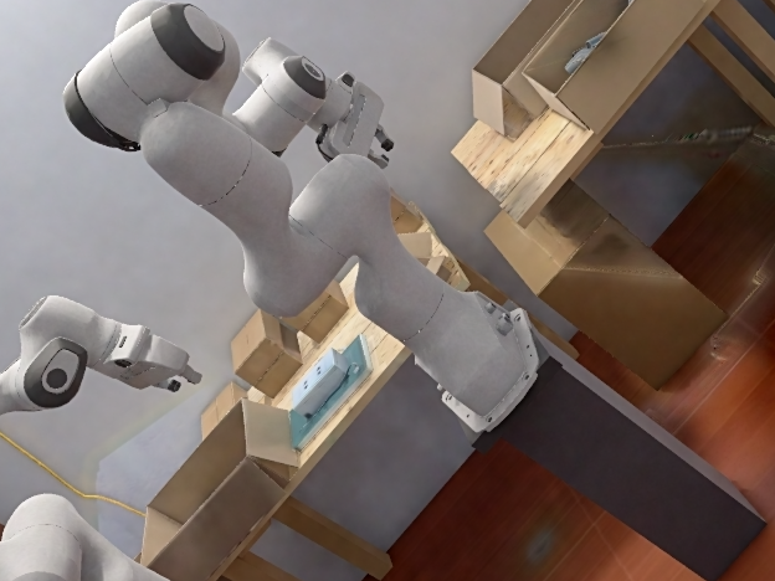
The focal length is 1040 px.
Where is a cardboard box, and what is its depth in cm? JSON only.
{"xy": [616, 312], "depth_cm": 207.5}
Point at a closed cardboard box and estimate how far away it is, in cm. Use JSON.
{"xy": [263, 327], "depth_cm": 217.2}
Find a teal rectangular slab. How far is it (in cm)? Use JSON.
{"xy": [301, 437], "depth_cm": 191.8}
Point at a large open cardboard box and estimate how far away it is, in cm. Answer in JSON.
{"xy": [260, 437], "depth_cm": 190.8}
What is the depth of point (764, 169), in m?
2.36
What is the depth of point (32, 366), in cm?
166.5
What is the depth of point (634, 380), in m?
2.24
